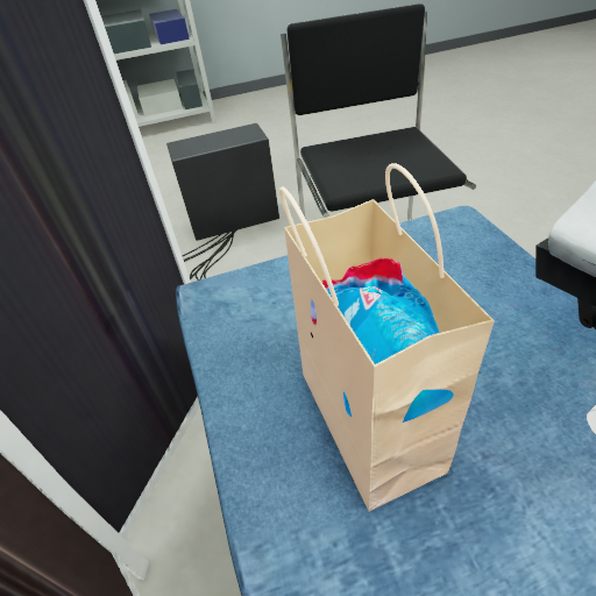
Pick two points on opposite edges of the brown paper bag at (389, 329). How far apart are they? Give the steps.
Real size: about 29.7 cm
Edge pixels: (335, 215), (452, 460)
Size in pixels = sqrt((452 - 335)^2 + (460 - 215)^2) = 272 px
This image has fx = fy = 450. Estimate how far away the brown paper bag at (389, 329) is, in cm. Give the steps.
Depth = focal length * real size / size in pixels = 450 * 29.7 / 272 = 49.1 cm
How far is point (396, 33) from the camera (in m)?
1.534
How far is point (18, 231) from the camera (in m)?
0.657
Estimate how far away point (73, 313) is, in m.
0.783
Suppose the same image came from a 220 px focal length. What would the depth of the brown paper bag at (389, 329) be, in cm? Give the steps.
Depth = focal length * real size / size in pixels = 220 * 29.7 / 272 = 24.0 cm
